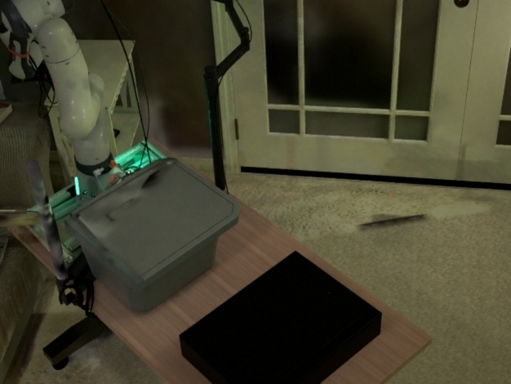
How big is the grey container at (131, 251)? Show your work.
True size: about 44.1 cm
Edge pixels: (93, 274), (216, 187)
Apparent size = sqrt((216 - 93)^2 + (274 - 187)^2) = 151 px
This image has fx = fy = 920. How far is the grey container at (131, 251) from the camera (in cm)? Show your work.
Distance = focal length * true size / apparent size = 920 * 44.1 / 151 = 268.7 cm
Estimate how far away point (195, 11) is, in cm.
363.9
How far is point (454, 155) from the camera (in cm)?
380.3
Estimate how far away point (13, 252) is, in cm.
333.0
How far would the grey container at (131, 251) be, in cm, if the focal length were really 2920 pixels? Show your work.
Distance = focal length * true size / apparent size = 2920 * 44.1 / 151 = 852.8 cm
